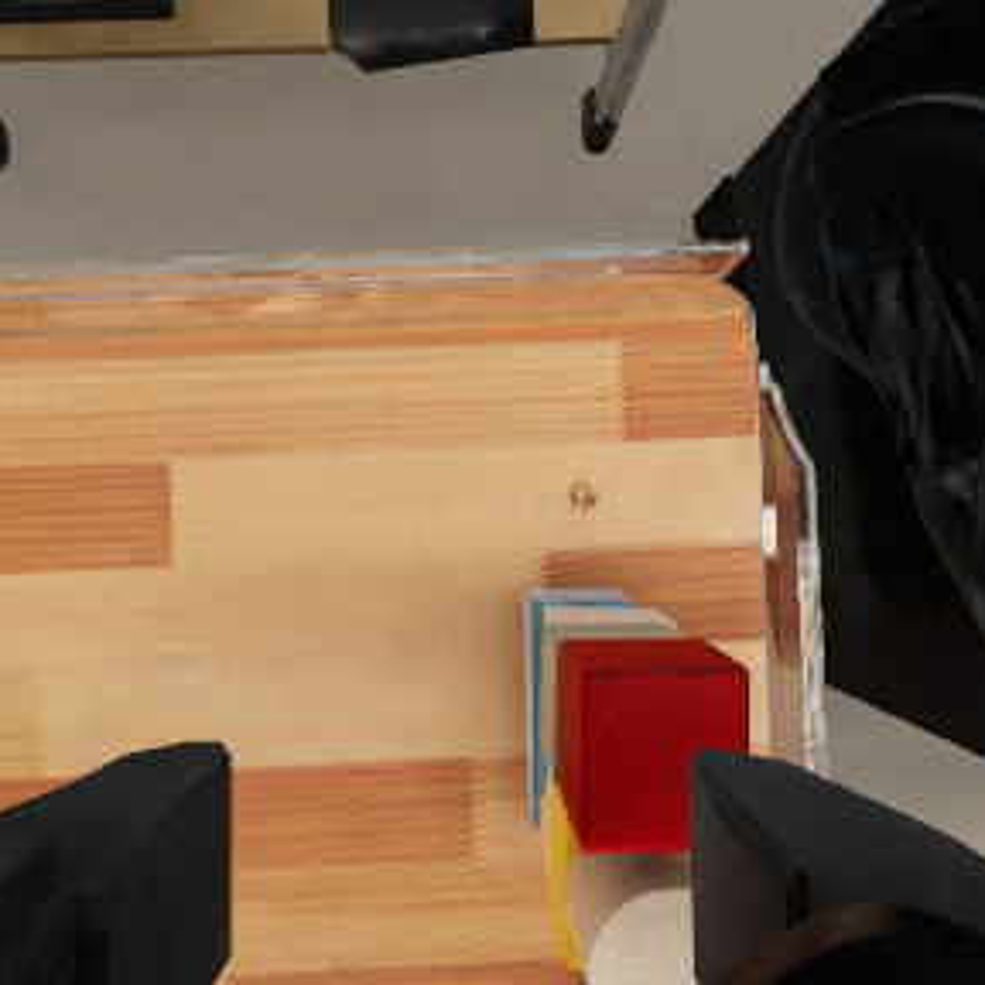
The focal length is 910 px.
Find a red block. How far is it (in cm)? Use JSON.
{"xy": [689, 692], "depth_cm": 15.1}
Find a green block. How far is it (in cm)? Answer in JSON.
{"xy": [555, 706], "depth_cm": 18.0}
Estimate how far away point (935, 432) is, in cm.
39.5
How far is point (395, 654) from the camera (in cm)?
26.6
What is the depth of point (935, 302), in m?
0.376
